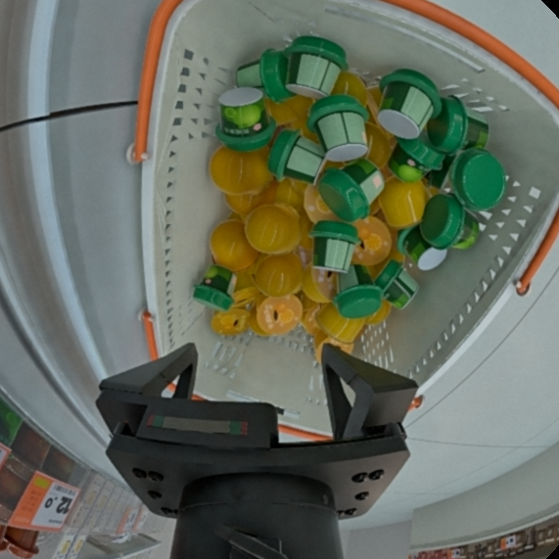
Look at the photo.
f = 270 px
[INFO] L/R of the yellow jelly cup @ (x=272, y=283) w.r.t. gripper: right
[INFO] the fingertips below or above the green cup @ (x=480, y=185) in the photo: below
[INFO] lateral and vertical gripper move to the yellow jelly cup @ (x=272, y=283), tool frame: 0.6 in right, 0.9 in down
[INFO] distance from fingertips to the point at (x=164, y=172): 6.4 in
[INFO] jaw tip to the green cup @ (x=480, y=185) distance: 9.0 in
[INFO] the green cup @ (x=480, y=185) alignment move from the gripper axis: 7.5 in right, 4.6 in up
